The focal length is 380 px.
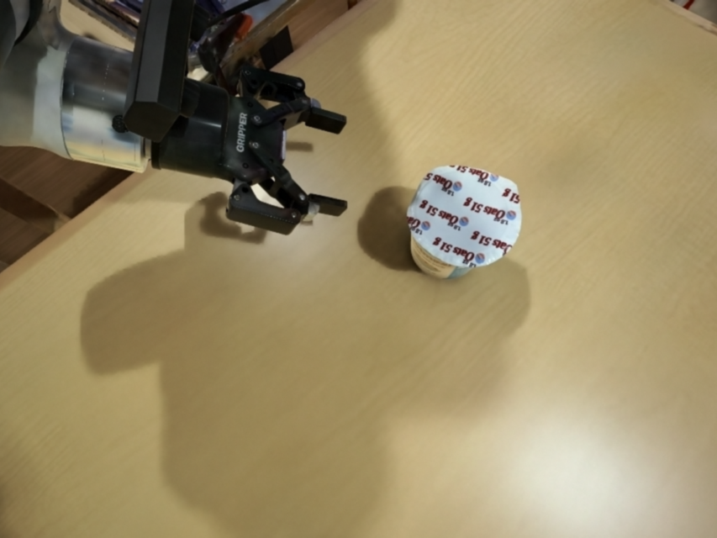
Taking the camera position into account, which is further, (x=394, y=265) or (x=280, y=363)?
(x=394, y=265)

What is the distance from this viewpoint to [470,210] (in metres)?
0.334

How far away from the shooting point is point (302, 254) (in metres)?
0.412

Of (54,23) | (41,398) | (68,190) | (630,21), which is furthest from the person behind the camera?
(68,190)

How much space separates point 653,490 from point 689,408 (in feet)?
0.271

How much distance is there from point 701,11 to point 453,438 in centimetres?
91.6

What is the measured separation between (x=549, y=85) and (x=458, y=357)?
361 mm

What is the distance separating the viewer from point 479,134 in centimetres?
45.5

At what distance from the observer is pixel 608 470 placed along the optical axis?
337 millimetres

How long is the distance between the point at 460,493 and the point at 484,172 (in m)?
0.286

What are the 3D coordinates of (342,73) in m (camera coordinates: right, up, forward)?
(-0.022, 0.257, 0.493)

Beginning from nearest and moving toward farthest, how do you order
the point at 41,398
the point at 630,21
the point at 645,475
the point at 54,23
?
the point at 54,23 → the point at 645,475 → the point at 41,398 → the point at 630,21

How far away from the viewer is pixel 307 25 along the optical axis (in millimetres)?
1569

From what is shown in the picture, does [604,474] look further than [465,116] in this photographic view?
No

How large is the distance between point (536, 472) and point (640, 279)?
0.221 meters

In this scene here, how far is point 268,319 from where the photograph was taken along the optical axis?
1.277 feet

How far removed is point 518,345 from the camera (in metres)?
0.374

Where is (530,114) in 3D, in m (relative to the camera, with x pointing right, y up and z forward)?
(0.209, 0.187, 0.462)

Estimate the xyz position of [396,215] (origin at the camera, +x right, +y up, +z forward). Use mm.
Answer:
(42, 60, 424)

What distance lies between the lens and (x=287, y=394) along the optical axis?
0.365 m

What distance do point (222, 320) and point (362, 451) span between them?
0.191 meters

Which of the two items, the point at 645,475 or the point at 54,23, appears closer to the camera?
the point at 54,23

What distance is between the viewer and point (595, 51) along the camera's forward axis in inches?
19.28
